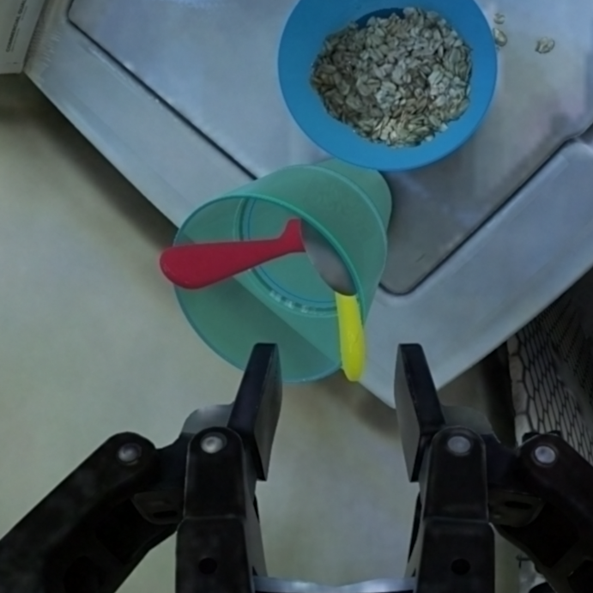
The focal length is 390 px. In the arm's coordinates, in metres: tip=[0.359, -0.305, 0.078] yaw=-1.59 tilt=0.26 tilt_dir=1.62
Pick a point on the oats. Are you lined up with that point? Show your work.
Oats: pixel (359, 118)
Where the gripper would land: (342, 356)
Error right in the picture: about -0.026 m (as if seen from straight overhead; perspective puts the point's pixel right of the landing spot)
Error up in the picture: about 0.068 m
Picture right, in the arm's axes = (cos(yaw), sin(yaw)) = (cos(-1.59), sin(-1.59)) = (-0.019, -1.000)
Picture up, in the arm's axes = (-sin(yaw), cos(yaw)) = (1.000, -0.019)
Move = error right * picture right + error up * picture up = -0.026 * (-0.019, -1.000) + 0.068 * (1.000, -0.019) = (0.068, 0.025) m
Target = tip + move = (0.359, -0.305) + (0.068, 0.025) = (0.427, -0.280) m
Length of the move = sqrt(0.068^2 + 0.025^2) = 0.072 m
Lined up (within 0.02 m)? 0.072 >= 0.02, so no
